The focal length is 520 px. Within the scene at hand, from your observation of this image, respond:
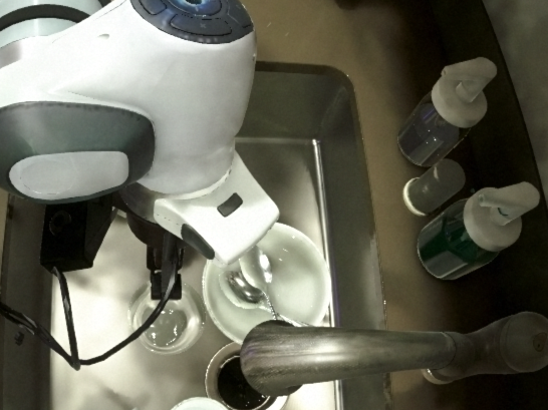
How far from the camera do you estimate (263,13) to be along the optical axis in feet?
2.10

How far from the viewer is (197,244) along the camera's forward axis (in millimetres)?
368

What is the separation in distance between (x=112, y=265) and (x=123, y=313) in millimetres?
68

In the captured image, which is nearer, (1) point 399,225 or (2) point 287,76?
(1) point 399,225

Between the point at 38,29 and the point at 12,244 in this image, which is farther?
the point at 12,244

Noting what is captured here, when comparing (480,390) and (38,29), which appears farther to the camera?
(480,390)

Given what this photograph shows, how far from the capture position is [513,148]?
53.4 centimetres

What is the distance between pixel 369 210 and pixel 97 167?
0.36m

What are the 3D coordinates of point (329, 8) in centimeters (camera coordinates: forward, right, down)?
(66.5, 7.8, -26.7)

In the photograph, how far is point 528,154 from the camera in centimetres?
50.8

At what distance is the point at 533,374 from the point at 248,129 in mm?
508

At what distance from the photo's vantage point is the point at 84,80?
25.1 cm

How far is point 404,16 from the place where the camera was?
0.69 m

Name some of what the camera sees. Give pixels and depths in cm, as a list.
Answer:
- soap dispenser (423,125): 53.3 cm
- tap spout (273,342): 32.0 cm
- tap lever (531,348): 34.2 cm

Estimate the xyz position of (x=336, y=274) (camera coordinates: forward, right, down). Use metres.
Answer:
(0.706, 0.087, 0.095)

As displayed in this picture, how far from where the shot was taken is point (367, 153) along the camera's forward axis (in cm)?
58.6

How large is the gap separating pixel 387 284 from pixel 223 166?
0.26 meters

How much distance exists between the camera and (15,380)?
19.53 inches
